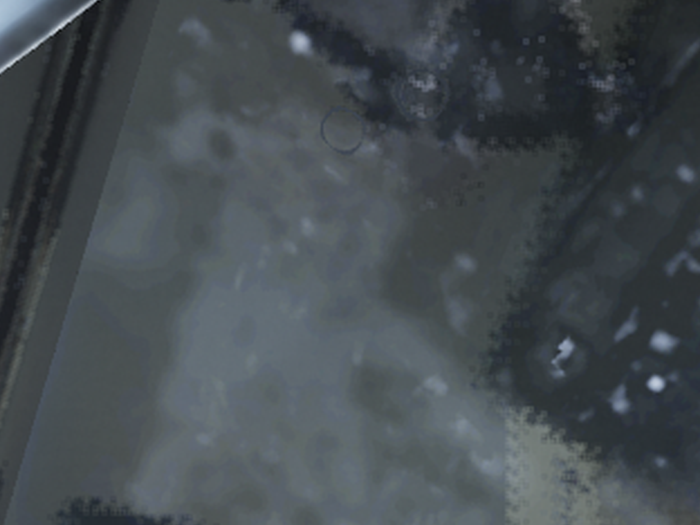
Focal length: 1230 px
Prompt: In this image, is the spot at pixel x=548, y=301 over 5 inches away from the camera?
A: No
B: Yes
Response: B

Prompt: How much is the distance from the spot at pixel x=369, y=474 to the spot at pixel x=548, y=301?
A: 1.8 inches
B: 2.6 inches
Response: B

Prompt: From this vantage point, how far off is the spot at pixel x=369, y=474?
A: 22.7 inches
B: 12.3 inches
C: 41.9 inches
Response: B

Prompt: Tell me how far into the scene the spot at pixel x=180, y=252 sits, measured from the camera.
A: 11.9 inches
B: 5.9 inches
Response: A

